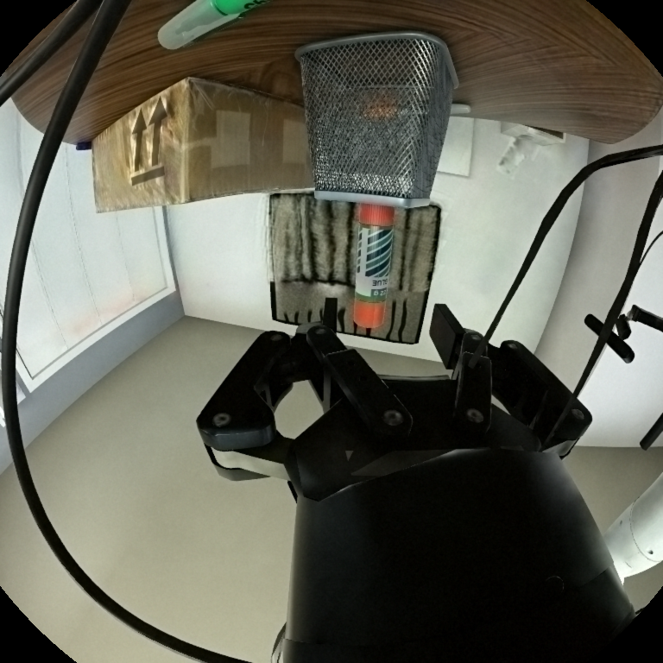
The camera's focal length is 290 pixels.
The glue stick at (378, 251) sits 20.2 cm from the camera.
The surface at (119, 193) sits 22.8 cm from the camera.
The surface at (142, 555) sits 86.4 cm from the camera.
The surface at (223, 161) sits 20.5 cm from the camera.
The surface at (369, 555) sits 3.3 cm from the camera.
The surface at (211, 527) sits 107.9 cm from the camera.
